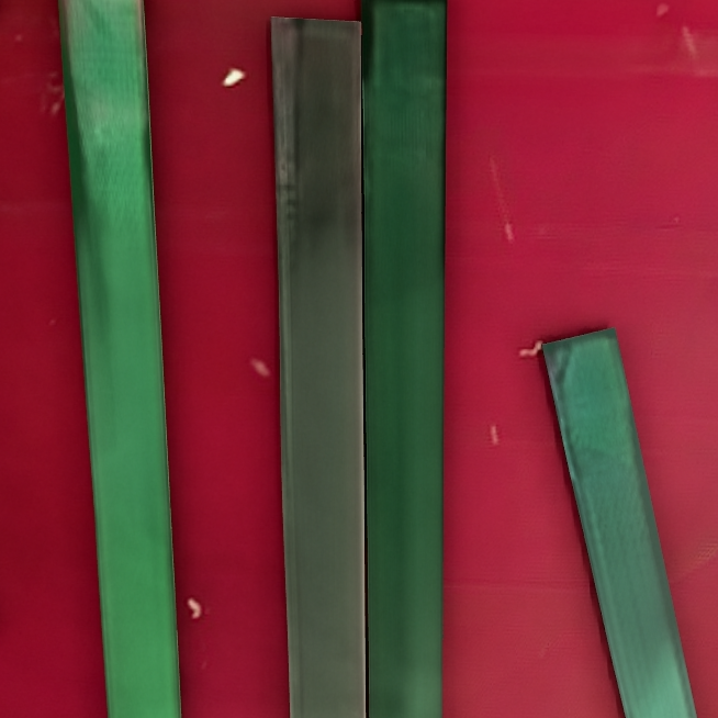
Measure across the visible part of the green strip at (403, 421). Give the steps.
Actual size ≈ 1.7 cm
Opposite edges: (365, 421), (443, 421)
Size in the image = 443 − 365 = 78 px
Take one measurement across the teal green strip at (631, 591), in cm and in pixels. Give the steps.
Actual size ≈ 1.6 cm
Opposite edges: (598, 599), (668, 584)
Size in the image = √((668 − 598)² + (599 − 584)²) = 72 px
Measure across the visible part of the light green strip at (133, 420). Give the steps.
Actual size ≈ 1.7 cm
Opposite edges: (88, 423), (165, 418)
Size in the image = √((165 − 88)² + (423 − 418)²) = 77 px
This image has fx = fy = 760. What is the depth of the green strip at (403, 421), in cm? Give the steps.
Distance from the camera = focal length × actual size ÷ size in the image = 760 × 1.7 ÷ 78 = 16.6 cm
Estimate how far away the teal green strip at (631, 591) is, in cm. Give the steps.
Distance from the camera = focal length × actual size ÷ size in the image = 760 × 1.6 ÷ 72 = 16.9 cm
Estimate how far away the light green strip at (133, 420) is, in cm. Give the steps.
Distance from the camera = focal length × actual size ÷ size in the image = 760 × 1.7 ÷ 77 = 16.8 cm
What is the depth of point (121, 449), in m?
0.164
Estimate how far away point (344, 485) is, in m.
0.166
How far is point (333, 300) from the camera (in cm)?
15.9
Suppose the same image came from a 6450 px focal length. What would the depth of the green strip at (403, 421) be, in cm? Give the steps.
Distance from the camera = focal length × actual size ÷ size in the image = 6450 × 1.7 ÷ 78 = 140.6 cm
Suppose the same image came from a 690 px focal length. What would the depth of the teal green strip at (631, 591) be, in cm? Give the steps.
Distance from the camera = focal length × actual size ÷ size in the image = 690 × 1.6 ÷ 72 = 15.3 cm
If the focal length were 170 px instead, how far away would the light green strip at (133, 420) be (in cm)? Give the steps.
Distance from the camera = focal length × actual size ÷ size in the image = 170 × 1.7 ÷ 77 = 3.8 cm
